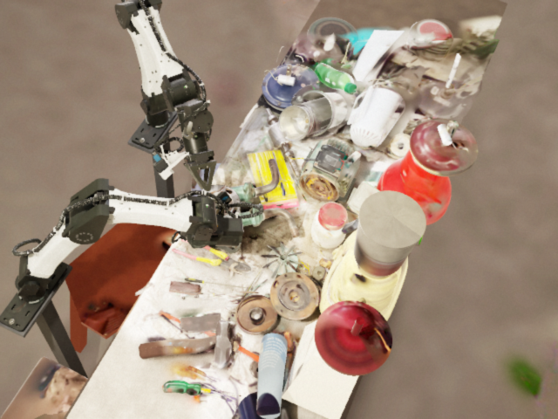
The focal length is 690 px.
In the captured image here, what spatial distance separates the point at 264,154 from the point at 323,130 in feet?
0.61

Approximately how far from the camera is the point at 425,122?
1796 mm

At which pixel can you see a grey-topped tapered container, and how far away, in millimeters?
[401, 216], 1428 millimeters

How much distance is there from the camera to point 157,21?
169.4 centimetres

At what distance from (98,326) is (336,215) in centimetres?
77.5

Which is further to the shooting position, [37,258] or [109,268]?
[109,268]

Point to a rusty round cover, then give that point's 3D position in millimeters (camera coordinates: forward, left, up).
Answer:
(244, 316), at (1740, 86, -268)

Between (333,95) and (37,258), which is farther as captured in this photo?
(333,95)

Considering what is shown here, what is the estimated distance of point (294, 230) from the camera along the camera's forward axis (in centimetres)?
184.0

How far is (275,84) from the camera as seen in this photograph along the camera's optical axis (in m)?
2.11

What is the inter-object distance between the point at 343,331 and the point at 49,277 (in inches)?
27.23

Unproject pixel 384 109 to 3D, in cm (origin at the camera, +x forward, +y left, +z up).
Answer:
(201.9, -30.5, 29.0)

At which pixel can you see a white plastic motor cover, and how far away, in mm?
(376, 128), 1996 mm

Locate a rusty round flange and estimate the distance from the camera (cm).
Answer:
(284, 291), 173.1 cm

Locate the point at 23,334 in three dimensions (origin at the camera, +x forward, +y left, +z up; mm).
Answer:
(1666, 614, -300)

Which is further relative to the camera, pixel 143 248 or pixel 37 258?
pixel 143 248

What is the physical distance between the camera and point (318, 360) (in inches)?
58.62

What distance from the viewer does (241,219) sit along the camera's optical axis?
1591 millimetres

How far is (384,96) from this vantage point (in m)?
2.03

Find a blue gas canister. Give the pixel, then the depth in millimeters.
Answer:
(268, 401), 1530 millimeters

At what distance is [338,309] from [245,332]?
12.19 inches

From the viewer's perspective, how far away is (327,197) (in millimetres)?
1913
